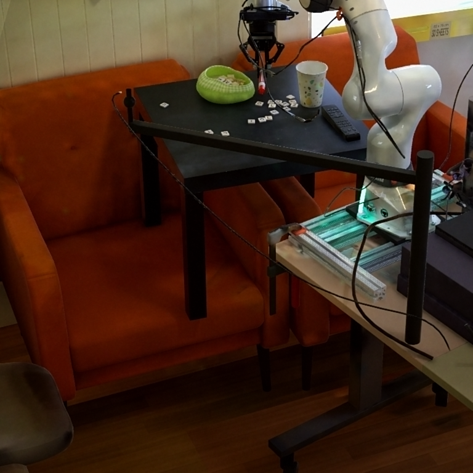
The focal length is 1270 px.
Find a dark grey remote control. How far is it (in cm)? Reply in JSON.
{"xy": [331, 111], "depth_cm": 351.0}
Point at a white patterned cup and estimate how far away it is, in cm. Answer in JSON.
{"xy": [310, 74], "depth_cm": 350.8}
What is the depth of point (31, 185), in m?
3.820
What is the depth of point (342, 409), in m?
3.670
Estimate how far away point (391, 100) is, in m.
3.052
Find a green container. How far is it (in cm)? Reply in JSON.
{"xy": [206, 84], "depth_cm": 360.3}
